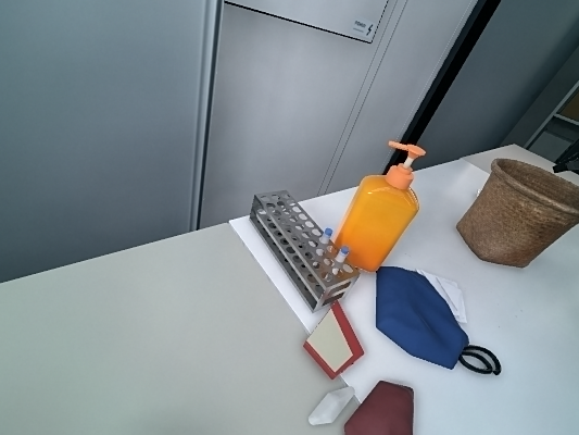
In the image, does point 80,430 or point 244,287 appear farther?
point 244,287

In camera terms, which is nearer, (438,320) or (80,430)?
(80,430)

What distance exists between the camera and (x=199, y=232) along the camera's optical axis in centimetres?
60.3

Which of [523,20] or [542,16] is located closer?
[523,20]

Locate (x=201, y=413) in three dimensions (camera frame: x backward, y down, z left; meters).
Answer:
(-0.360, 0.253, 0.113)

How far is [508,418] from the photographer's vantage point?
46.1 centimetres

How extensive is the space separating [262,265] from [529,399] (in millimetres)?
540

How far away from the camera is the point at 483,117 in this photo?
242.5 centimetres

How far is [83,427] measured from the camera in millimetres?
320

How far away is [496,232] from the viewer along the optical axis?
2.470 feet

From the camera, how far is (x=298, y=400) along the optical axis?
401 millimetres

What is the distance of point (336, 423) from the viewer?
15.42 inches

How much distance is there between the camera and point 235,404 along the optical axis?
0.378 m

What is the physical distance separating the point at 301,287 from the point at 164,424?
0.956ft

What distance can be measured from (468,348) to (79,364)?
2.117 ft

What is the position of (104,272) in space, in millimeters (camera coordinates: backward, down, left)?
(-474, 94, 313)

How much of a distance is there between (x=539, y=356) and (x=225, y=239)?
0.705 m
